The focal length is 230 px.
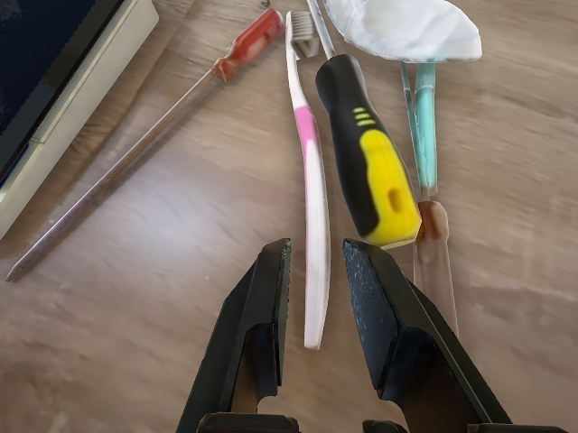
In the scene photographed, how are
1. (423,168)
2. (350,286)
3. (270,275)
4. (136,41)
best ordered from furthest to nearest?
(136,41) > (423,168) > (350,286) > (270,275)

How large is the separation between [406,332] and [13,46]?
0.21 metres

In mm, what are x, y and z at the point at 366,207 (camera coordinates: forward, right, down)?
(92, 31, -4)

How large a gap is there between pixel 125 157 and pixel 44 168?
0.04 meters

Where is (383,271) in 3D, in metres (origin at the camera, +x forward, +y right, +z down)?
(0.063, 0.026, 0.015)

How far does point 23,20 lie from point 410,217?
218 mm

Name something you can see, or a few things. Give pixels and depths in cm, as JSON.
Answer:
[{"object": "red screwdriver", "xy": [244, 44], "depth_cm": 13.7}, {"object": "green toothbrush", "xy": [428, 69], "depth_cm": 12.4}, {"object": "pink-gripped toothbrush", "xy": [299, 39], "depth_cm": 13.5}]

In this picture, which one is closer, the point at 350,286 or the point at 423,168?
the point at 350,286

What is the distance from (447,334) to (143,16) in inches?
8.47

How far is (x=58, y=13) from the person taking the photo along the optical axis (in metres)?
0.12

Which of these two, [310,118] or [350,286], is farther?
[310,118]

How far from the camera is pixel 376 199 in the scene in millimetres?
90

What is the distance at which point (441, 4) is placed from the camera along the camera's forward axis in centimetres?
11.4

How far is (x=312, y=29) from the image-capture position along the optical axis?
137 millimetres

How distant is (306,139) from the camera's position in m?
0.12

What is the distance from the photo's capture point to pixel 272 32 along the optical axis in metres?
0.14

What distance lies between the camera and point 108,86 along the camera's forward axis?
137 millimetres

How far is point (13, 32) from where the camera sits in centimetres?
12.1
